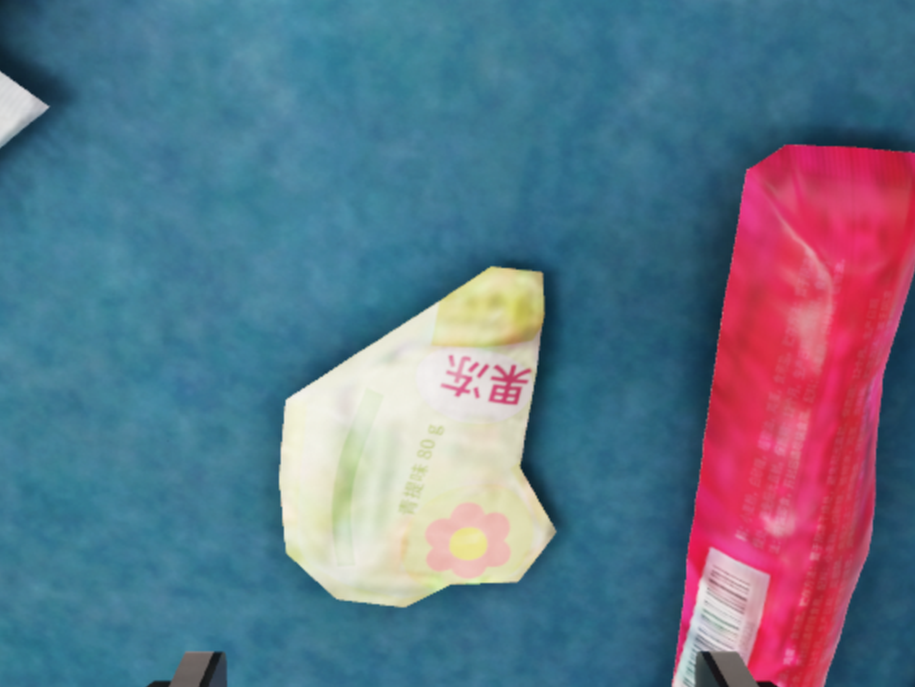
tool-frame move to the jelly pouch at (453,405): Right 0.2 cm; up 2.0 cm; forward 13.3 cm.
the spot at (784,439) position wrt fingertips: Right 9.8 cm; up 1.5 cm; forward 11.3 cm.
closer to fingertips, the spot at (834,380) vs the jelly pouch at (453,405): The jelly pouch.
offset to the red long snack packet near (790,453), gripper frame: Right 10.0 cm; up 1.1 cm; forward 11.3 cm.
